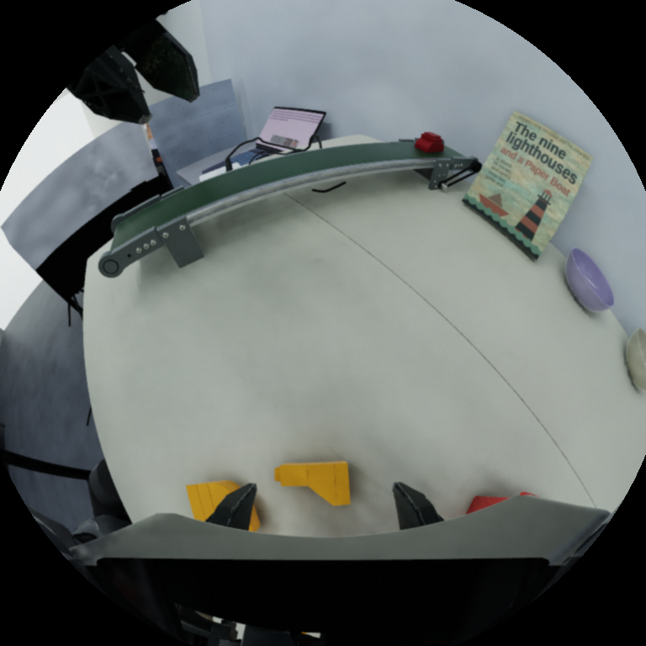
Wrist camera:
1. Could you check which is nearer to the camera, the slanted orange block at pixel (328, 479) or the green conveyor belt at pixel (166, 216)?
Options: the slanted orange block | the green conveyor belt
the slanted orange block
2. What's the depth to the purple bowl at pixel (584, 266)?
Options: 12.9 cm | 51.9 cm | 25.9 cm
25.9 cm
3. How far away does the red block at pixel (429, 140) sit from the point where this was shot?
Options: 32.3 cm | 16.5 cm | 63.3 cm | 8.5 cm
32.3 cm
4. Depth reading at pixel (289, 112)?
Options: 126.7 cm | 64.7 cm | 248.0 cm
64.7 cm
